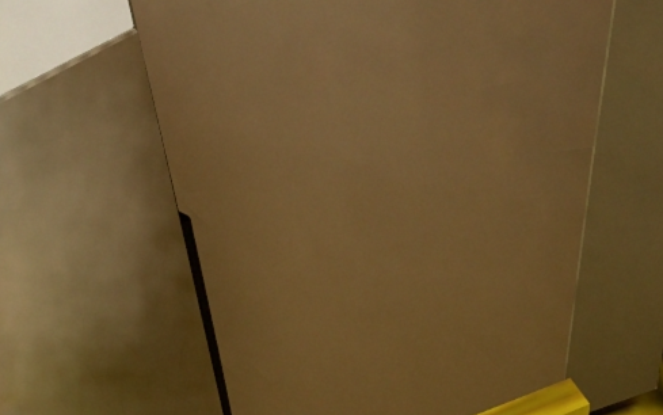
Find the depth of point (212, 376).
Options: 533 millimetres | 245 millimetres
533 millimetres
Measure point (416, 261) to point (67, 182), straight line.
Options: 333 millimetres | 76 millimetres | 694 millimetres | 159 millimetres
159 millimetres
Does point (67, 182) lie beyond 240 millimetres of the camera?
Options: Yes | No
Yes
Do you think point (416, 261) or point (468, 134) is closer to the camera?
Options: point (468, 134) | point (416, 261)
point (468, 134)
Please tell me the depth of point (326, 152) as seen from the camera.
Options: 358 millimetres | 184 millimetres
358 millimetres
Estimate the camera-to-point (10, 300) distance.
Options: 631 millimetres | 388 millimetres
388 millimetres
